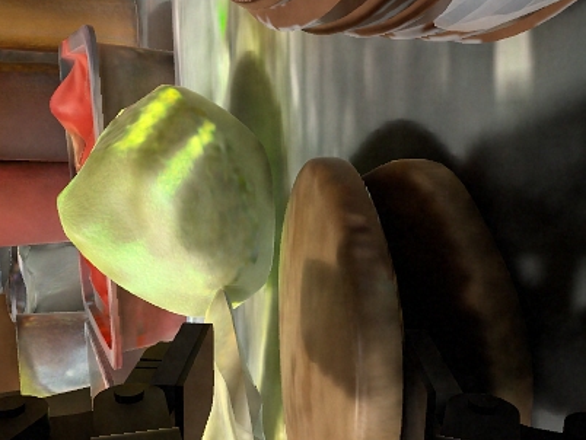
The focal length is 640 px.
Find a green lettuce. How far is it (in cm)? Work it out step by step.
Pixel: (203, 185)
Endpoints: (96, 144), (270, 266)
Size in pixels = √((270 − 96)² + (266 − 144)²) = 213 px
Actual size ≈ 8.4 cm
Depth = focal length × actual size / size in pixels = 640 × 8.4 / 213 = 25.2 cm
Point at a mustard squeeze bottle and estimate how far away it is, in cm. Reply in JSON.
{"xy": [6, 5], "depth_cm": 51.1}
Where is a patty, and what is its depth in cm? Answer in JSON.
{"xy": [338, 347], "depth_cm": 14.0}
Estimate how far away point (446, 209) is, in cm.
14.8
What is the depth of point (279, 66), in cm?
25.8
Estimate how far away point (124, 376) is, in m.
0.421
